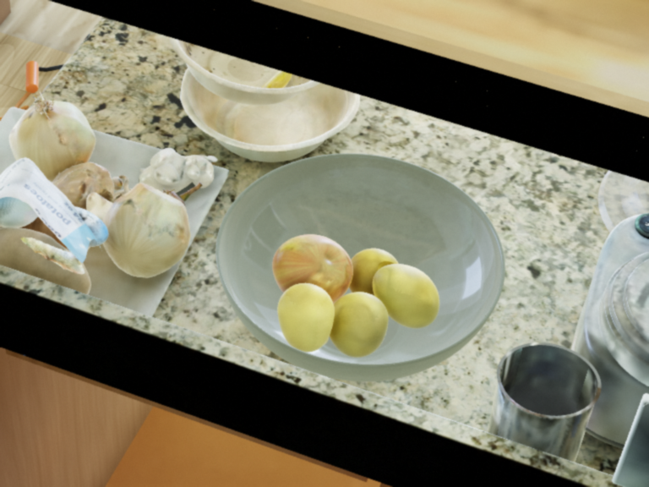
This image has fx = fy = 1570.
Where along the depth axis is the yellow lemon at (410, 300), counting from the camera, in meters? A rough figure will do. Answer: 1.6 m
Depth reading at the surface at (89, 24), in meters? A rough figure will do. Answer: 3.4 m
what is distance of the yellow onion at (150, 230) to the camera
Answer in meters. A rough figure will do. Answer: 1.6 m
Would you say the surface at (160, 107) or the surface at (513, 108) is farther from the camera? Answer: the surface at (160, 107)
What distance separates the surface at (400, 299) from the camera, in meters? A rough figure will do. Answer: 1.6 m
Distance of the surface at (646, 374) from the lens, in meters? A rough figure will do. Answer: 1.4 m
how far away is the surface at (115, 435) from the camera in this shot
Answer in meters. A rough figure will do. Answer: 2.4 m
